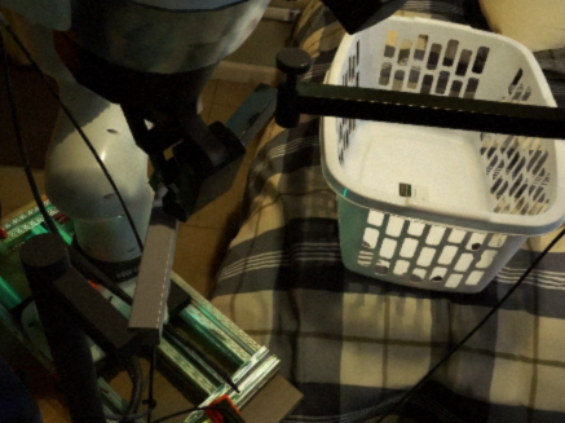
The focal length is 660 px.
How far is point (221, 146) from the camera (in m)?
0.30
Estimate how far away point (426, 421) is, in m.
1.24
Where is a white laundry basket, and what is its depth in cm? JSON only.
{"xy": [433, 228], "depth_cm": 130.0}
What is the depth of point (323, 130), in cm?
108.8
